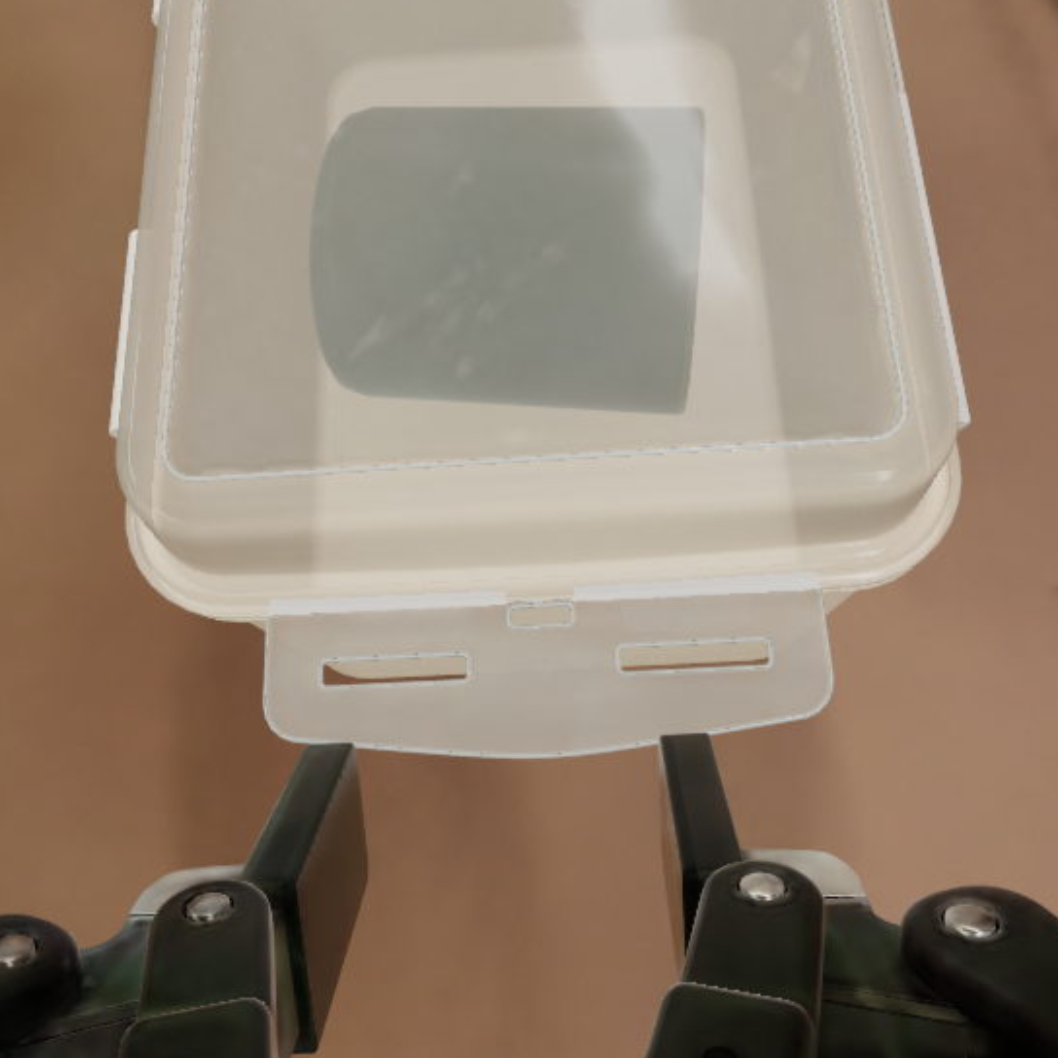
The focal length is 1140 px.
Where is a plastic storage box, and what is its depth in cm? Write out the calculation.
Position in the image: (491, 12)
Opposite edges: (130, 233), (933, 233)
Size in the image = 933 - 130 = 803 px
Physical size: about 13.7 cm
Distance = focal length * physical size / size in the image = 1140 * 13.7 / 803 = 19.4 cm
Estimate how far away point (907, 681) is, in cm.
29.3
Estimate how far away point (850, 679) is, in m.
0.295
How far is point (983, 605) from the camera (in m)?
0.299
